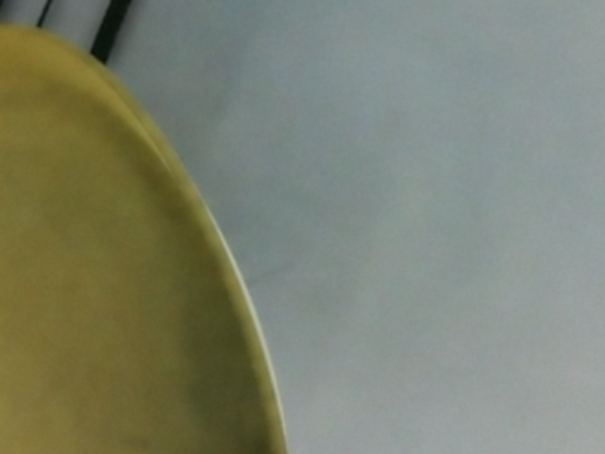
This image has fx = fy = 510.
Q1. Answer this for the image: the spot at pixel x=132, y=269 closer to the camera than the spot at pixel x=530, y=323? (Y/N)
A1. Y.

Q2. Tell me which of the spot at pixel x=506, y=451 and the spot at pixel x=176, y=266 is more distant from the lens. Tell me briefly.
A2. The spot at pixel x=506, y=451 is more distant.

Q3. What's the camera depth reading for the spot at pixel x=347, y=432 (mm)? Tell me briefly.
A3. 209 mm, roughly.

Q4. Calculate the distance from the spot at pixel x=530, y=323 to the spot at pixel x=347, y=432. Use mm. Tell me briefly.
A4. Roughly 88 mm in a straight line.

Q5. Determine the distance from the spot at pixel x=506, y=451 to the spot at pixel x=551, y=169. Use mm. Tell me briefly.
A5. Just about 118 mm.

